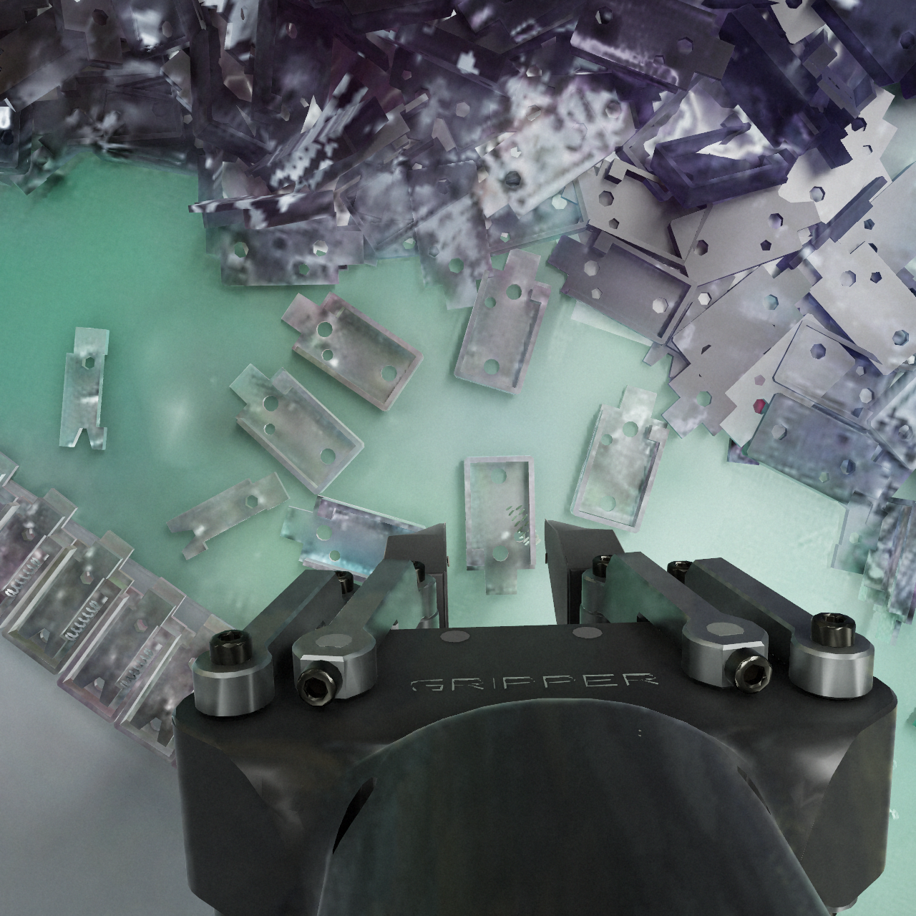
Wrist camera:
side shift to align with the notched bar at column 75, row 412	11.1 cm to the left
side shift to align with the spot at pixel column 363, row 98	3.3 cm to the left
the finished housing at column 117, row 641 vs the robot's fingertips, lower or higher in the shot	lower
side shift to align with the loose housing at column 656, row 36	4.0 cm to the right
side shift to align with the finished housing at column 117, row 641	9.9 cm to the left
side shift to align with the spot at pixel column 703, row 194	5.3 cm to the right
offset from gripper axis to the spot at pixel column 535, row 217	1.2 cm to the right, 7.9 cm up
